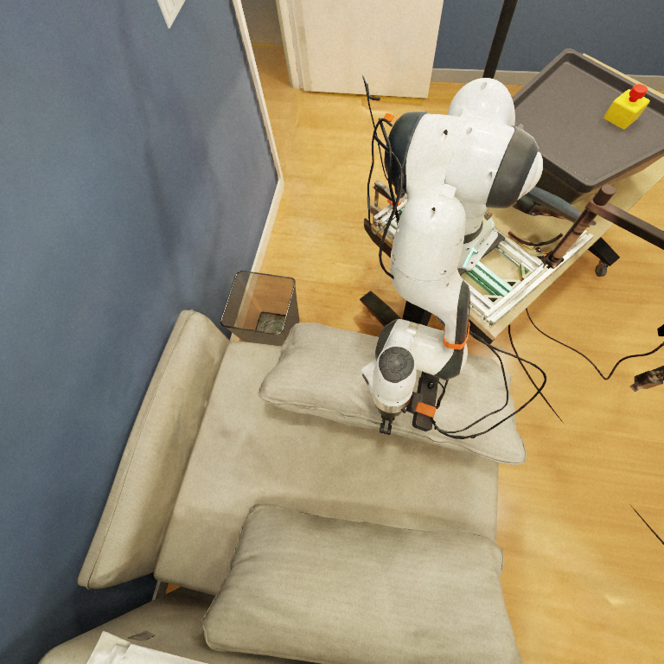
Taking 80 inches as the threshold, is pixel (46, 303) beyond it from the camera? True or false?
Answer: false
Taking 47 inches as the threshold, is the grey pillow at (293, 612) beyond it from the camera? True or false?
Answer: false
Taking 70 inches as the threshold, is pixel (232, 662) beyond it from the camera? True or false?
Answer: false
